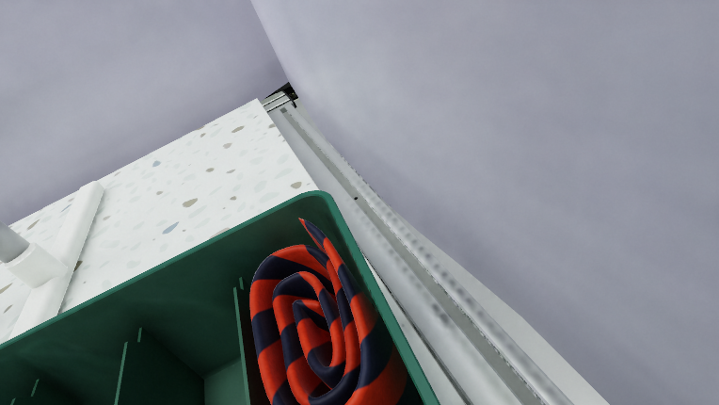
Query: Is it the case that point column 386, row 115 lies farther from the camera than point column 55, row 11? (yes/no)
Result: no
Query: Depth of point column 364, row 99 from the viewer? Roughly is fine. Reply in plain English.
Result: Somewhere near 0.28 meters.
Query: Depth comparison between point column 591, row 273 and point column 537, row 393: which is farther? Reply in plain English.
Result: Point column 537, row 393 sits farther back.
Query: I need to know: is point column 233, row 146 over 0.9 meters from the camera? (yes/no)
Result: no
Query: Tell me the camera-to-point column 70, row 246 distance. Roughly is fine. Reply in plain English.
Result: Roughly 0.41 meters from the viewpoint.
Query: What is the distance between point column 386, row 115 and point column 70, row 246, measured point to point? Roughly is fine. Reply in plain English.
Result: The distance is about 0.37 meters.
